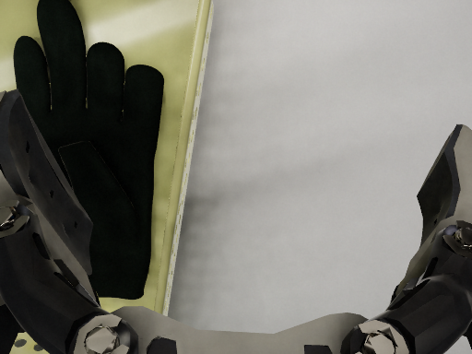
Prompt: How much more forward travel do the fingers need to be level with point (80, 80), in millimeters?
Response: About 101 mm

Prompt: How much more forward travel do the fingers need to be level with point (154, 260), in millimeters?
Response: About 31 mm

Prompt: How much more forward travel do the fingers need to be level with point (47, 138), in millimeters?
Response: About 78 mm

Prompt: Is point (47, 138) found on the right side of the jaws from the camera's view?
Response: No

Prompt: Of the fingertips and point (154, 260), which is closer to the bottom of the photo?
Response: Point (154, 260)

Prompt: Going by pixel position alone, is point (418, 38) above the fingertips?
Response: Yes

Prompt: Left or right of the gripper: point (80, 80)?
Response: Left

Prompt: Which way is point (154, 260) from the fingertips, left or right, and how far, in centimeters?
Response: 6.7 cm left

